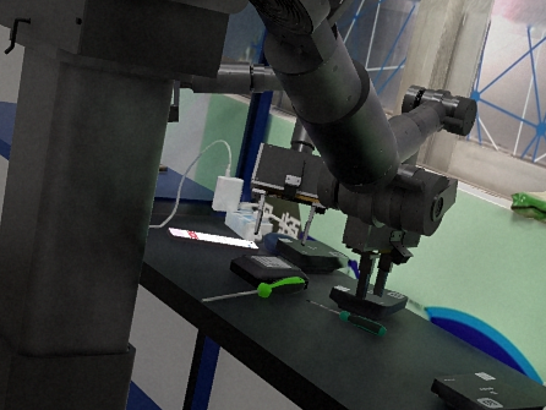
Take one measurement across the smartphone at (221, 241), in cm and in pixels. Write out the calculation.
Real size ~ 17.6 cm
Endpoints: (167, 233), (258, 247)
Size in the image = sqrt((258 - 167)**2 + (247 - 233)**2) = 92 px
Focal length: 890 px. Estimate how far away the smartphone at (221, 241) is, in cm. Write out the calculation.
Depth = focal length * real size / size in the image = 890 * 17.6 / 92 = 170.3 cm
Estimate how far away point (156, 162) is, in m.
1.08
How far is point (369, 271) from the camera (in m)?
1.38
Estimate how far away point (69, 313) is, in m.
1.08
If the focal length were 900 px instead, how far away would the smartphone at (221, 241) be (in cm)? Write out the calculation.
Depth = focal length * real size / size in the image = 900 * 17.6 / 92 = 172.2 cm
